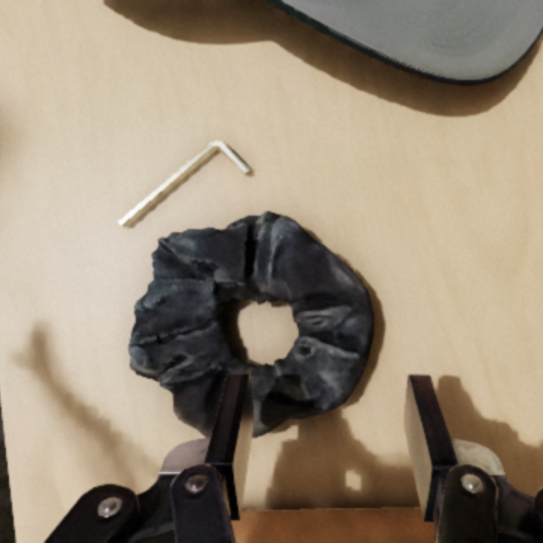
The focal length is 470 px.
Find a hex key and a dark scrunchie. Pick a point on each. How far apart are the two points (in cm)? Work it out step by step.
Hex key: pixel (122, 222), depth ≈ 20.5 cm
Dark scrunchie: pixel (252, 251), depth ≈ 19.1 cm
Offset across the image ≈ 6.0 cm
Depth offset = 20.5 - 19.1 = 1.4 cm
Straight-line distance = √(offset across the image² + depth offset²) = √(6.0² + 1.4²) = 6.2 cm
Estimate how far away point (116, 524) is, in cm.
10.1
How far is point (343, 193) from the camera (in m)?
0.21
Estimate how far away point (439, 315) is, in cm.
20.6
